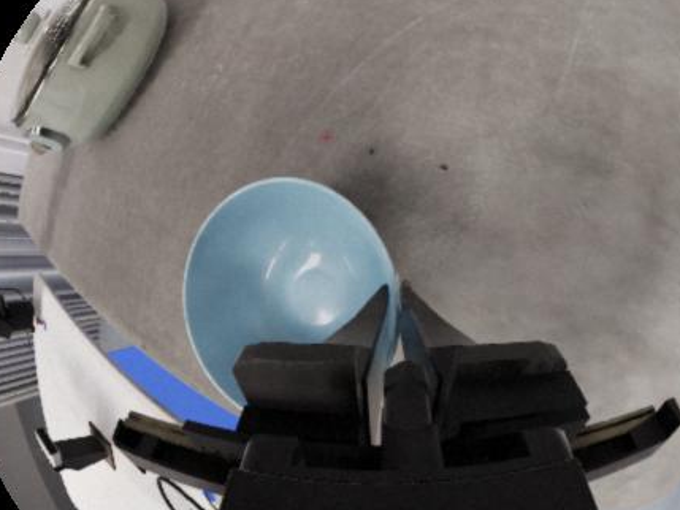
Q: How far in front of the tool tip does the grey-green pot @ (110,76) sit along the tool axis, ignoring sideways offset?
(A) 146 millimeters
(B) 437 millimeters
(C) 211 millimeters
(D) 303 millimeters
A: A
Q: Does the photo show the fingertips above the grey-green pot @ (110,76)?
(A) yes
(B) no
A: B
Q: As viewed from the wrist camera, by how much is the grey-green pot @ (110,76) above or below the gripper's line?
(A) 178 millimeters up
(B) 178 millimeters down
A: A
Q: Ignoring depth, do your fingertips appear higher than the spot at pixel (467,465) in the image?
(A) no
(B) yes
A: B
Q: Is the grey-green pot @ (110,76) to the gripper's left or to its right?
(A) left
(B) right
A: A
